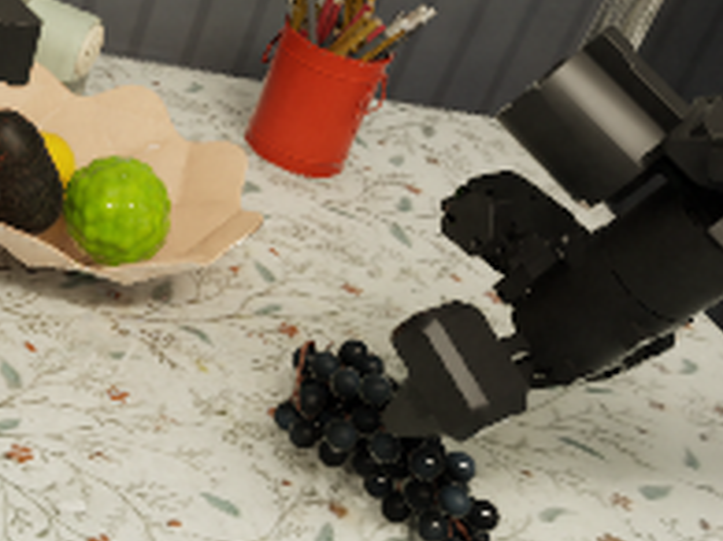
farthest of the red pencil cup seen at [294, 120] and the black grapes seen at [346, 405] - The red pencil cup
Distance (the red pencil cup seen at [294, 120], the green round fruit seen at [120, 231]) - 28.6 centimetres
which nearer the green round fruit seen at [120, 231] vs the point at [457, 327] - The point at [457, 327]
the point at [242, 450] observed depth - 76.7 centimetres
